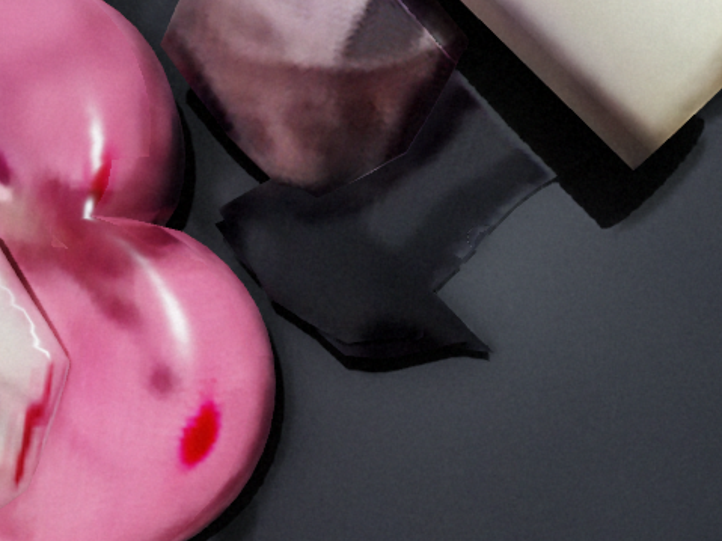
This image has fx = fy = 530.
Q1. Tell me if the black fabric scrap at (365,255) is beyond 7.6 inches from the camera. Yes or no?
A1. No.

Q2. Depth estimate for the spot at pixel (15,161), please.
A2. About 3.7 inches from the camera.

Q3. depth from camera for the spot at pixel (272,86)
A3. It's about 4.0 inches away.

